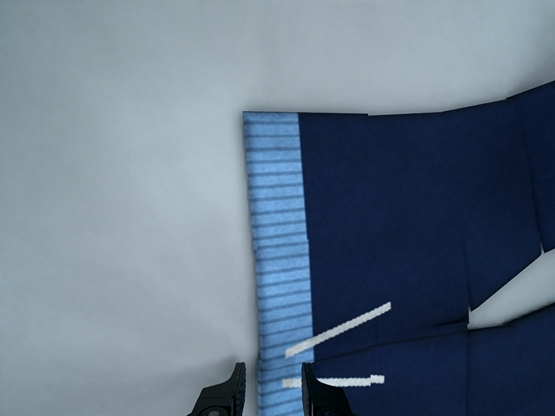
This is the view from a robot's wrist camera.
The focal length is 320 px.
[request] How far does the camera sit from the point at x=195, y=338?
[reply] 16.9 cm
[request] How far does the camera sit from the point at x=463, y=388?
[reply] 22.9 cm
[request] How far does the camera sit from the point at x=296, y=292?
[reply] 18.4 cm
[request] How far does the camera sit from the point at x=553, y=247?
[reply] 26.4 cm
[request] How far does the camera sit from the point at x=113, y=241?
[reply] 15.4 cm
